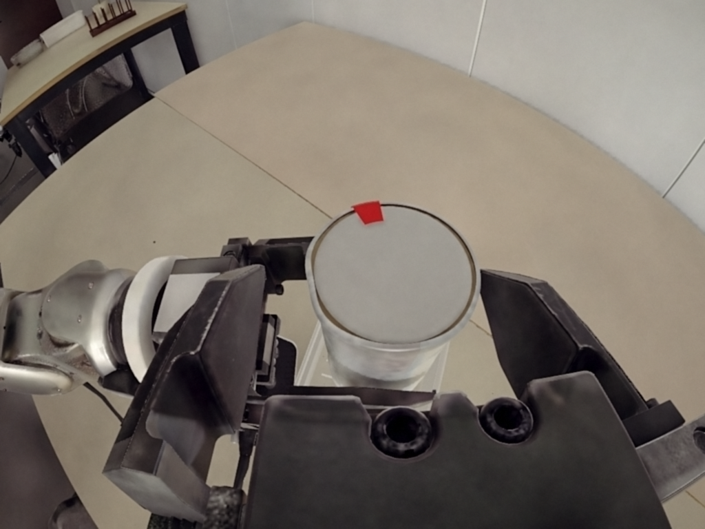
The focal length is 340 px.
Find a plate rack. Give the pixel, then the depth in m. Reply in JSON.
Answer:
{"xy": [129, 14], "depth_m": 0.921}

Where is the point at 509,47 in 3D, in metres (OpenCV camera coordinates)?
(0.259, -0.356, 0.442)

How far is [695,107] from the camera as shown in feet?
0.881

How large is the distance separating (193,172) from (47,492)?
56.31 inches

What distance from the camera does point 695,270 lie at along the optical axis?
1.031 feet

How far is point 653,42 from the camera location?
0.263m

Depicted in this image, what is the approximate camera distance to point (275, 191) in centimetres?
37.5

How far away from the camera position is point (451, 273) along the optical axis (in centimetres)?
9.7

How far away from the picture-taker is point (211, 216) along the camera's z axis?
1.175 ft

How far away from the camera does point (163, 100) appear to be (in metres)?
0.503

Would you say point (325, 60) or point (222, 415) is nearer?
point (222, 415)

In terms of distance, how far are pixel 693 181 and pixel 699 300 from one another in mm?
196

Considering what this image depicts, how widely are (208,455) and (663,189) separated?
655 millimetres

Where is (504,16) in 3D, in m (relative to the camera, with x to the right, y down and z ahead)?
(0.243, -0.394, 0.405)

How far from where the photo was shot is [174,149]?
1.395 ft

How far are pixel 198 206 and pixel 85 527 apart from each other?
0.454 meters

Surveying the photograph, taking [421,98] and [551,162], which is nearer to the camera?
[551,162]

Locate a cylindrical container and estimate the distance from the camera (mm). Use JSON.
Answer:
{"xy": [373, 303], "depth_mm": 92}
